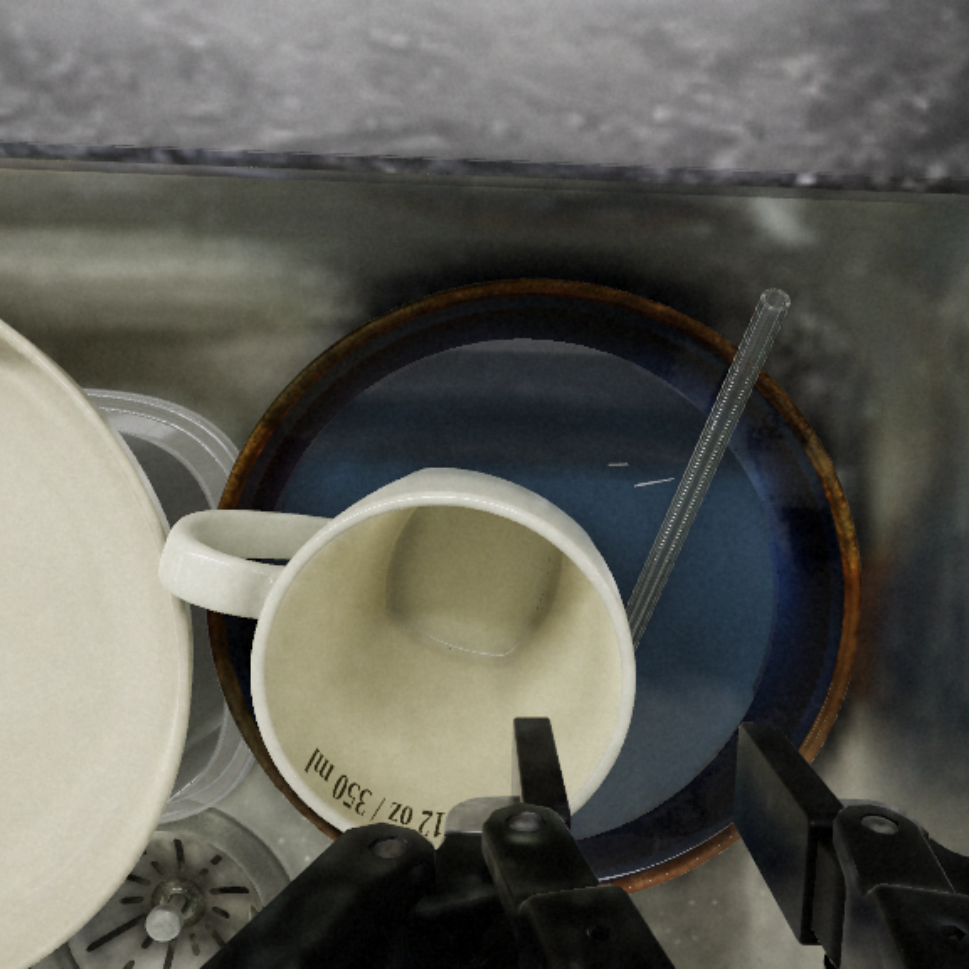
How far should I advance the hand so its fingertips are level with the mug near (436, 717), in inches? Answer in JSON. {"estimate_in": 4}
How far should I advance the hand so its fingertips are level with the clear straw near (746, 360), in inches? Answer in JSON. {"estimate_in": 4}
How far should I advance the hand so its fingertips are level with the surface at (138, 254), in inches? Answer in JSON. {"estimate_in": 6}
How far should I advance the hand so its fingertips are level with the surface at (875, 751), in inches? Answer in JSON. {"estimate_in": 4}
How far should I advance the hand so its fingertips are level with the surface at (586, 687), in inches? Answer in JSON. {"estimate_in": 3}
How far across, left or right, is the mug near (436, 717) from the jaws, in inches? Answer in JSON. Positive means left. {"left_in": 2}
